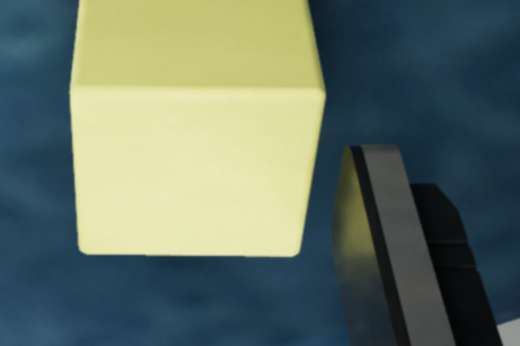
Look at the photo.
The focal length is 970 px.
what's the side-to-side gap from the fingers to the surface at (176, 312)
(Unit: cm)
right 0.7
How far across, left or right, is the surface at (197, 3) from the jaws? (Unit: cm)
right 0.9
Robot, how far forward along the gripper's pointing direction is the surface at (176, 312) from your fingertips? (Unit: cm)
3.2
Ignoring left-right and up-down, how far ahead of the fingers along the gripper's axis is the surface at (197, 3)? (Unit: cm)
1.7
